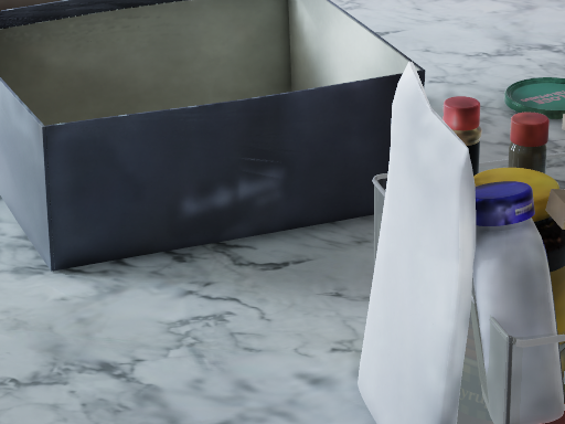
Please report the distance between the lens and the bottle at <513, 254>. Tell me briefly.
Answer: Depth: 1.15 m.
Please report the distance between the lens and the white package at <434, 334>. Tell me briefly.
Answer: Depth: 1.20 m.
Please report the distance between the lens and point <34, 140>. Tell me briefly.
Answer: Depth: 1.49 m.
